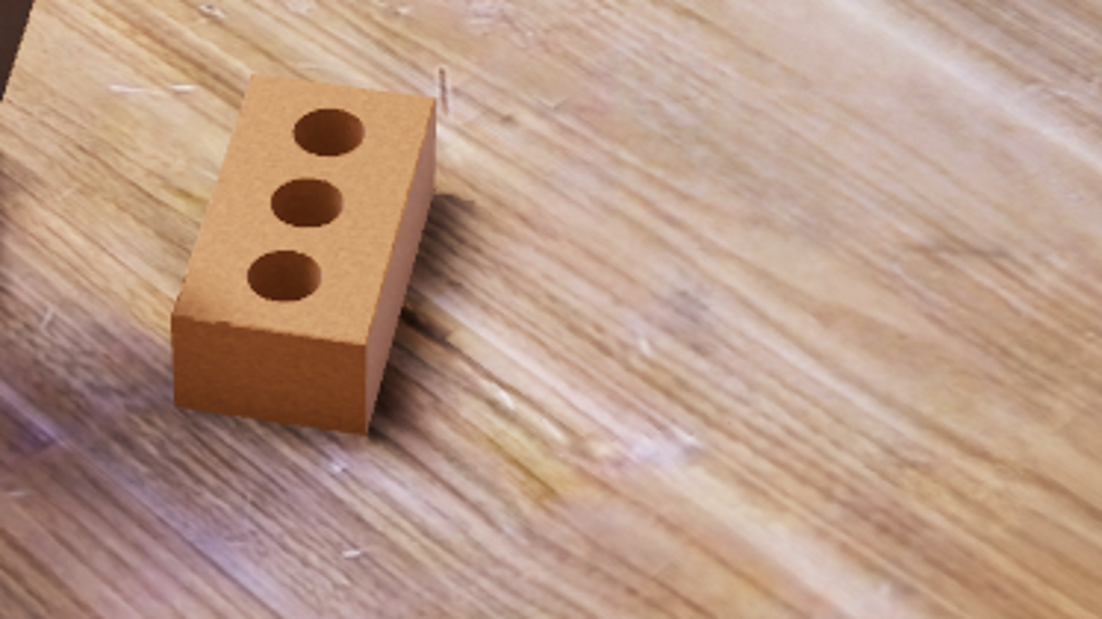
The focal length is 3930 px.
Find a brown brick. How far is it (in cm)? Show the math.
Location: (299, 154)
Edges: (203, 224), (409, 281)
Apparent size = √((409 − 203)² + (281 − 224)²) = 214 px
True size ≈ 6.0 cm
Depth = focal length × true size ÷ apparent size = 3930 × 6.0 ÷ 214 = 110.2 cm
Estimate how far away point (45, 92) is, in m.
1.139
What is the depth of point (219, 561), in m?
1.006
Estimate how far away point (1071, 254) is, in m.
1.075
